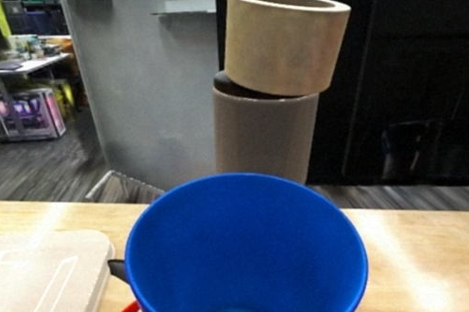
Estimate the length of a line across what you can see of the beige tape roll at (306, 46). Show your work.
Physical size ≈ 5.9 cm
Edge pixels: (226, 37), (338, 51)
Size in the image = √((338 - 226)² + (51 - 37)²) = 113 px
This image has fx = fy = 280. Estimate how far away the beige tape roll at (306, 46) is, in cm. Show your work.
Distance from the camera = focal length × physical size / size in the image = 280 × 5.9 / 113 = 14.6 cm
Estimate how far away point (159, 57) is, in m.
1.34
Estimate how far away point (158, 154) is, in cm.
168.0
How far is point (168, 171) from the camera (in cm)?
170.0
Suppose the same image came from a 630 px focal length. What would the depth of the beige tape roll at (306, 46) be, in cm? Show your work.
Distance from the camera = focal length × physical size / size in the image = 630 × 5.9 / 113 = 32.9 cm
